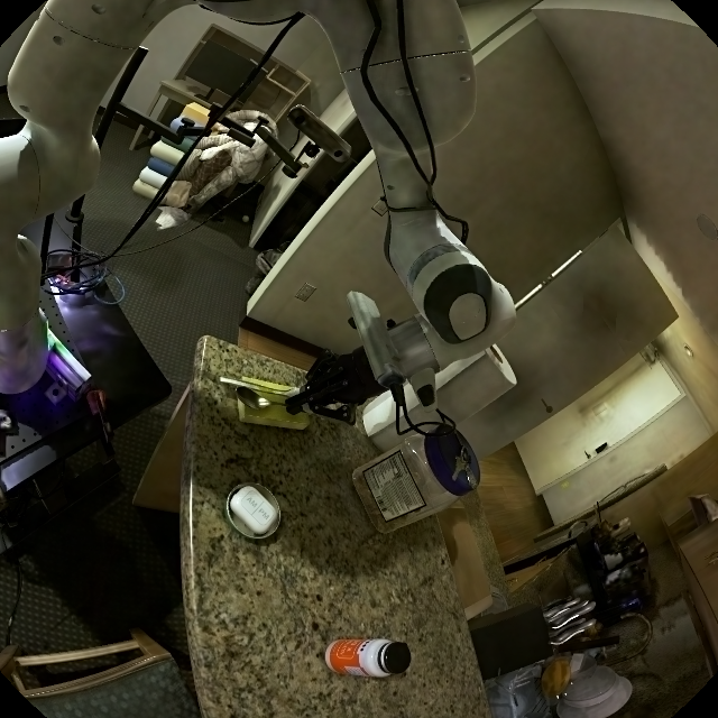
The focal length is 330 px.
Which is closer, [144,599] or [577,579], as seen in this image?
[144,599]

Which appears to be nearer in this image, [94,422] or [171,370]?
[94,422]

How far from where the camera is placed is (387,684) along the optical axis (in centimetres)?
29.8

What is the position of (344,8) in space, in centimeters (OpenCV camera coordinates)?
(-0.9, -23.5, 12.9)

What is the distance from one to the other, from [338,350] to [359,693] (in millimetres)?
2156

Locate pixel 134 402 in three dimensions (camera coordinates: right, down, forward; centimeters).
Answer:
(-45.2, 8.7, 54.8)

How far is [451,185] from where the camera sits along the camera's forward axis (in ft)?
5.021

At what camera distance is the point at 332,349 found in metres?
2.341

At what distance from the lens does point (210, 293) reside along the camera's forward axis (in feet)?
6.466

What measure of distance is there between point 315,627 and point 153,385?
0.558 metres

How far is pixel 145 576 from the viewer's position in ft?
2.684

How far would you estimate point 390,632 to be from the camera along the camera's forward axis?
369mm

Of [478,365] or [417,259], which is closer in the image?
[417,259]

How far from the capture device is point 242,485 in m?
0.374

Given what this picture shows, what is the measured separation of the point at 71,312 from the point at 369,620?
82.6 centimetres

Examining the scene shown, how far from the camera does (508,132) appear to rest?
1307 millimetres

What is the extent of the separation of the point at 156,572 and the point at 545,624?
1.223 m
